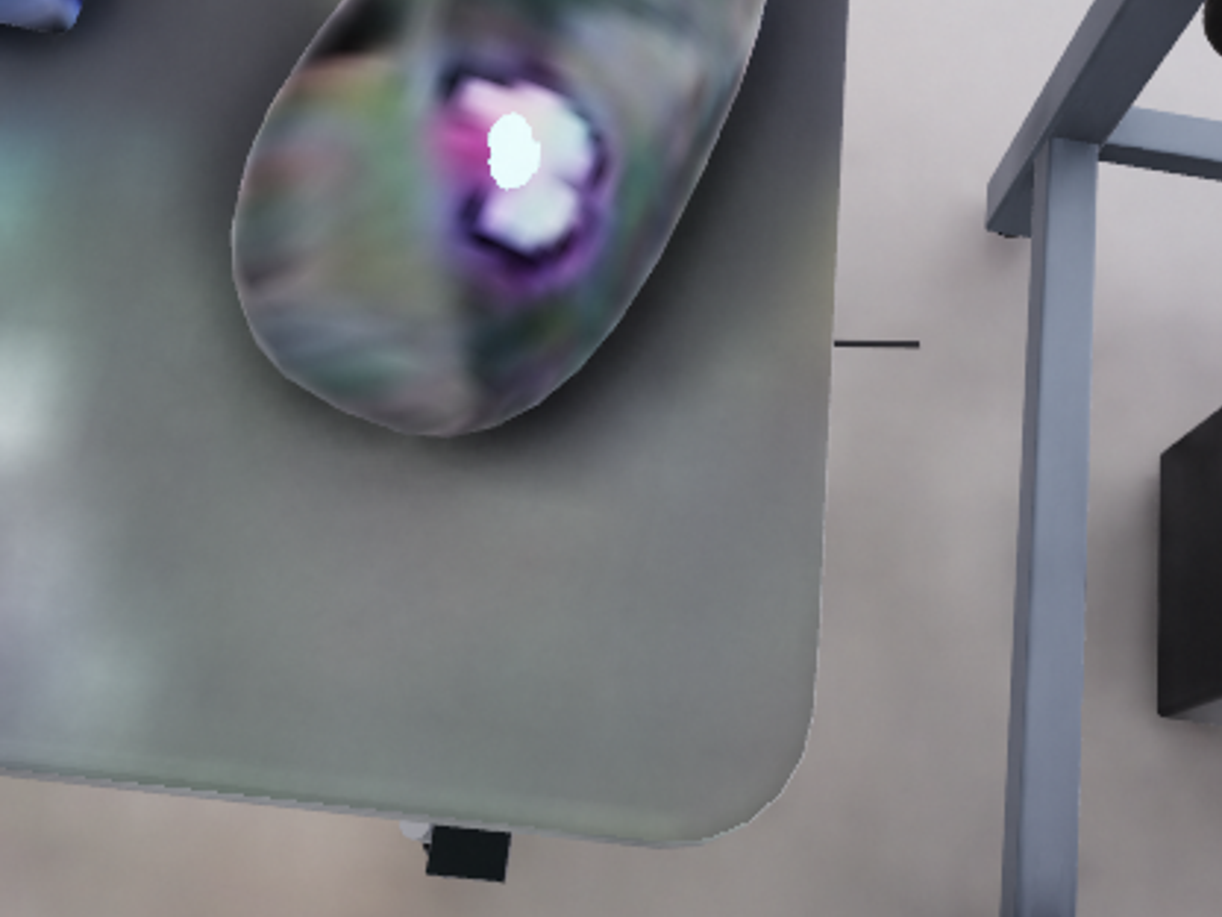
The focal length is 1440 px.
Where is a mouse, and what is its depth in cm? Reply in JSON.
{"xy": [541, 69], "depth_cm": 20.6}
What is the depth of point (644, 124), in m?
0.213
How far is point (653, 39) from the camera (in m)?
0.216
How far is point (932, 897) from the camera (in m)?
1.073
